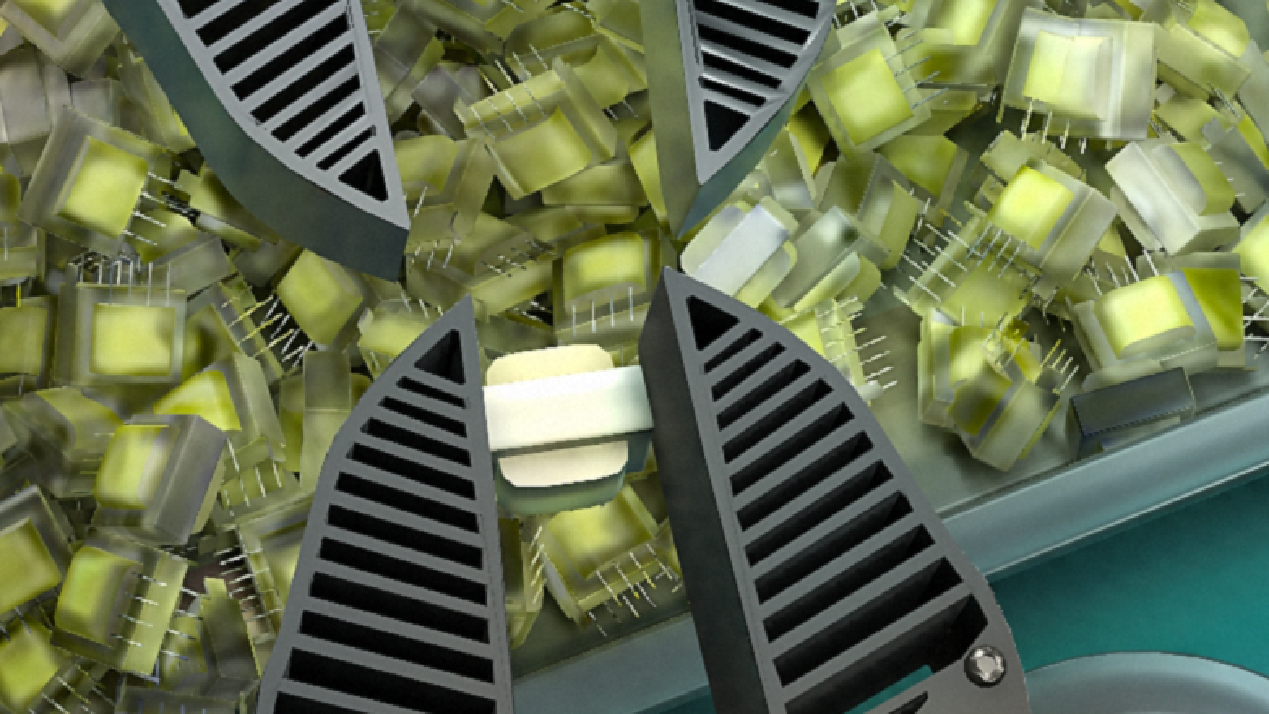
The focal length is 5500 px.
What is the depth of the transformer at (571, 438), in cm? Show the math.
True span ≈ 1.6 cm
Endpoints: (559, 347), (581, 509)
Span in pixels = √((581 - 559)² + (509 - 347)²) = 163 px
Depth = focal length · true span / span in pixels = 5500 · 1.6 / 163 = 54.0 cm
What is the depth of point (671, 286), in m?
0.496
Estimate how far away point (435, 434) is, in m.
0.491
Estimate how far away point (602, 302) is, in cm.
79.9
